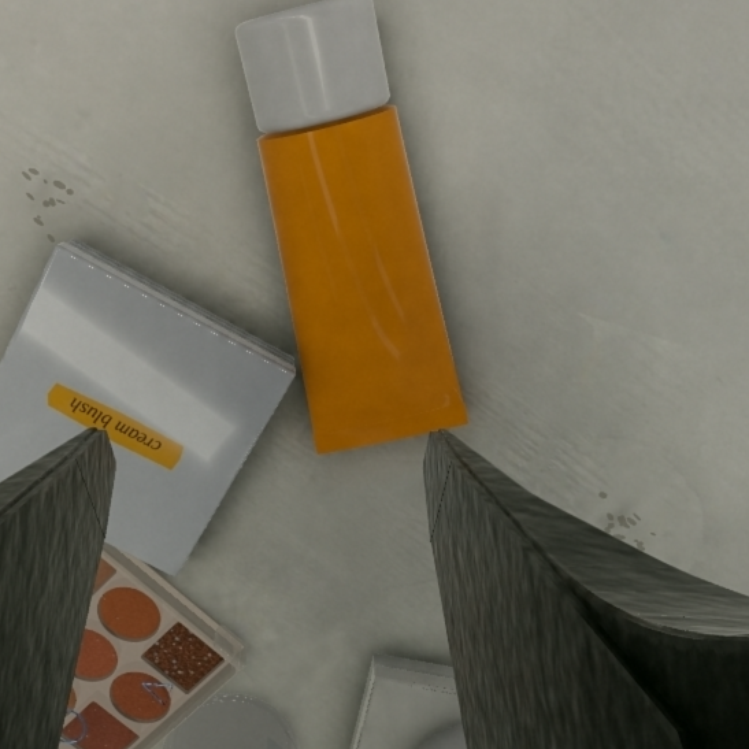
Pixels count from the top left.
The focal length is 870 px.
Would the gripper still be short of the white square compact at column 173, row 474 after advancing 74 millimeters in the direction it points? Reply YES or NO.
NO
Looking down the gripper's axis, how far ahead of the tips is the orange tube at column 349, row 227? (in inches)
That'd be 3.0 inches.
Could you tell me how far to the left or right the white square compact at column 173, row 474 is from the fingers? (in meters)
That's 0.027 meters left.
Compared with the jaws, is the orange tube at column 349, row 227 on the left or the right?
Looks like right.
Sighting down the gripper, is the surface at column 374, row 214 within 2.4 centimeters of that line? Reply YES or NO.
NO
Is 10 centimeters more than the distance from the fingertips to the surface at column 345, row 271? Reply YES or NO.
YES
